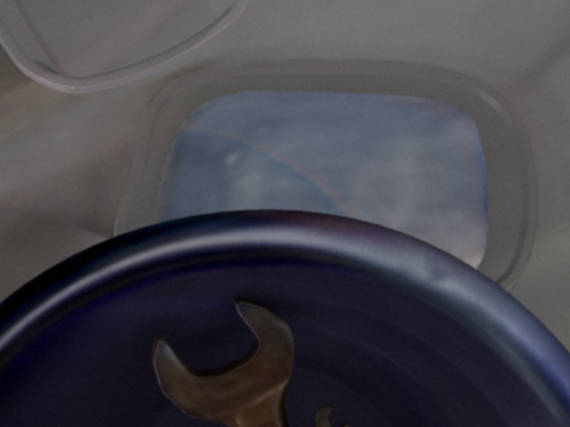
Tell me the distance from the viewpoint to the large rusty spanner at pixel 225,397.
A. 0.286 metres B. 0.988 metres C. 1.836 metres D. 0.532 metres
Answer: A
Looking at this photo, would you say pixel 546,203 is nearer to the camera than pixel 437,410?
A. Yes B. No
Answer: B
Can you tell how far pixel 246,100 is from the camera?
A. 0.195 metres B. 0.417 metres
Answer: B
Guess how far pixel 280,8 is from the lens.
A. 0.434 metres B. 0.199 metres
Answer: A
I'd like the distance from the camera to pixel 553,210.
A. 0.236 metres B. 0.812 metres C. 0.438 metres
Answer: C
